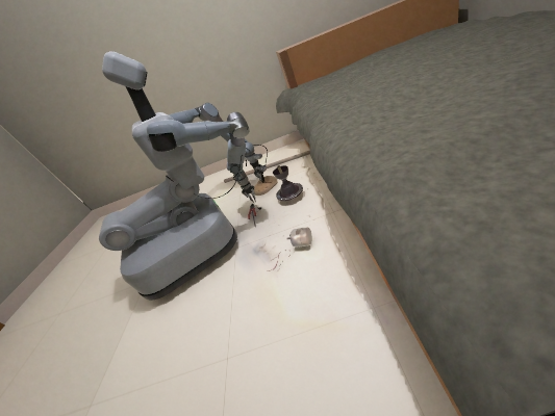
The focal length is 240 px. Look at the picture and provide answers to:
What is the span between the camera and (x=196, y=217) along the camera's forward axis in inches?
56.26

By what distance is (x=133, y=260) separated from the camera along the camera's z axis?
4.352ft

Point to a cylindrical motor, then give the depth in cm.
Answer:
(302, 240), 123.1 cm

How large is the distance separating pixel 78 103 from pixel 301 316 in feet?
8.337

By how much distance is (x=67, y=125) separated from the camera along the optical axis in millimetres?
2329

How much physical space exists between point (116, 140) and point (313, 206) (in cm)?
203.7

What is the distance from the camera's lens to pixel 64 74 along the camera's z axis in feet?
6.940

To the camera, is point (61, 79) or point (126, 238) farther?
point (61, 79)

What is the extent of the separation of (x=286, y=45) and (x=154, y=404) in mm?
2442

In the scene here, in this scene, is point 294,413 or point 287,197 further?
point 287,197

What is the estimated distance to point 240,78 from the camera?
2.180 m

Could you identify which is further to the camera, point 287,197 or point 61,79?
point 61,79

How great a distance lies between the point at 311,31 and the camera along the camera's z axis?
6.593 feet

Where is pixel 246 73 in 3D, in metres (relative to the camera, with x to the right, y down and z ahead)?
(-0.255, -1.174, 2.160)

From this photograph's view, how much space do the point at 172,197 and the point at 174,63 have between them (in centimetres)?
137.7

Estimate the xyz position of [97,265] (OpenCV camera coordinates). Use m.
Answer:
(-1.357, 0.446, 2.000)

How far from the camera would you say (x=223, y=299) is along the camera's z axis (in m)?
1.229

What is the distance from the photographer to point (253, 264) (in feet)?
4.376
